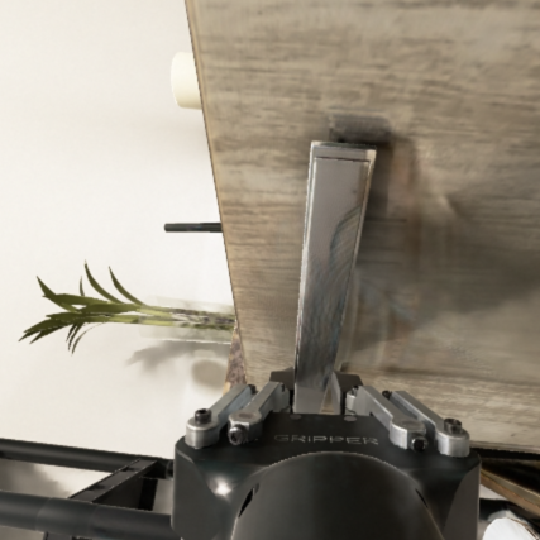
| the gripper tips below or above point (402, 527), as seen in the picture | above |
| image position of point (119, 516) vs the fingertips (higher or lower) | lower |
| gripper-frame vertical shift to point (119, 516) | 23.4 centimetres down |
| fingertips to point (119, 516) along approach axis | 20.4 centimetres |
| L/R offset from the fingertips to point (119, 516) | 22.0 centimetres left |
